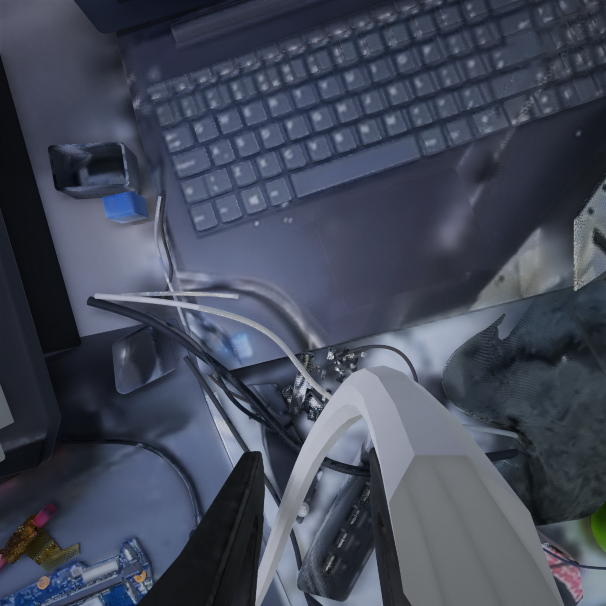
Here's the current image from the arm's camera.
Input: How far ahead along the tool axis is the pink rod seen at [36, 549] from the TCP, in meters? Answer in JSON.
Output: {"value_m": 0.076}
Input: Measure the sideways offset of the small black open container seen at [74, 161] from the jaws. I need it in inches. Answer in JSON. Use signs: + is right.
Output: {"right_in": -6.8}
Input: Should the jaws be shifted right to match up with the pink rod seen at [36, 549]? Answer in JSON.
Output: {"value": false}
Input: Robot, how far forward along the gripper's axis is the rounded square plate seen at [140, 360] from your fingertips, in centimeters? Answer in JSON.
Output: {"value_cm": 12.0}
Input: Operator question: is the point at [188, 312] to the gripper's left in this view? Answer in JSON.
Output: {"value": true}
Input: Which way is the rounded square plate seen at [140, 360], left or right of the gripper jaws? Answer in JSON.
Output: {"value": "left"}
